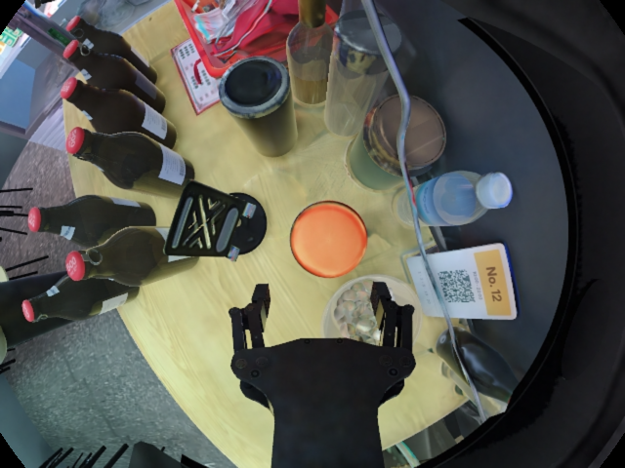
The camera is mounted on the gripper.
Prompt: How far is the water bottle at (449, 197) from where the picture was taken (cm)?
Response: 23.0 cm or so.

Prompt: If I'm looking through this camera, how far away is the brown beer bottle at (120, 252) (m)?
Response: 0.213 m or so.

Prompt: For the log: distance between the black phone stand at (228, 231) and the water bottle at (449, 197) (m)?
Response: 0.238 m or so.

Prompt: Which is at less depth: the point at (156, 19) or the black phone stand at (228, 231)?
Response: The black phone stand at (228, 231) is nearer the lens.

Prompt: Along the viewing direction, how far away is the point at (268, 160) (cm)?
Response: 38.9 cm.

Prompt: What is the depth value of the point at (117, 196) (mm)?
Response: The point at (117, 196) sits about 389 mm away.

